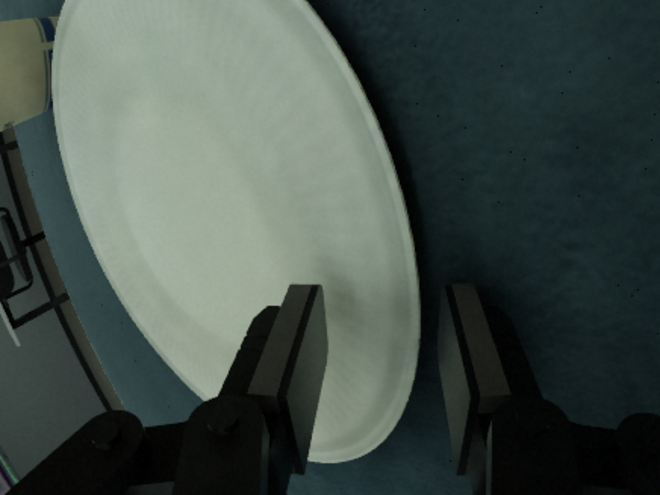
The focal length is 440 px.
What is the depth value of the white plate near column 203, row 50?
Around 9.9 centimeters.
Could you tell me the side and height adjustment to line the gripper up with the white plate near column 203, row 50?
4.7 centimeters left; 6.2 centimeters up.
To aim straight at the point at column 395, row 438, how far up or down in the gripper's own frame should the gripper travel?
6.0 centimeters down.
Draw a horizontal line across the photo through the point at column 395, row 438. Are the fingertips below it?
No.
